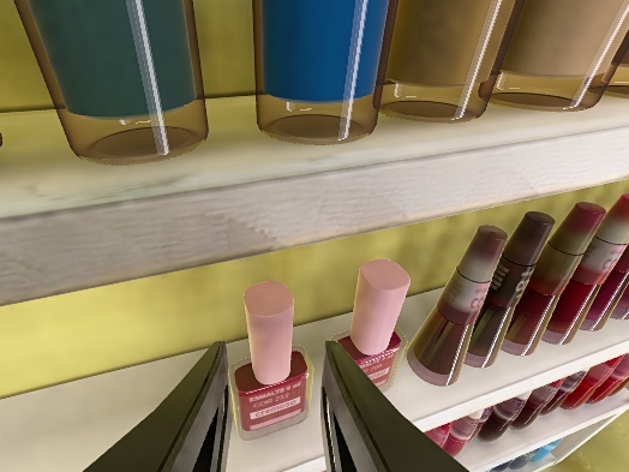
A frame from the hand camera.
1. distance camera the blue polish bottle seen at [319, 61]
Answer in a sentence.
I'd say 5.3 cm.
2. Estimate how far from the lens the spot at pixel [609, 381] is. Answer in a sentence.
It's 31.9 cm away.
3. Judge whether the teal polish bottle seen at [126, 69] lies more than 3 cm away from the camera. (yes/no)
yes
4. The ruby bottle seen at [283, 400] nearer to the lens than the spot at pixel [509, 263]? (yes/no)
yes
5. For my depth test, please say which of the spot at pixel [275, 327] and the spot at pixel [396, 266] is the farther object. Answer in a sentence.
It would be the spot at pixel [396, 266].
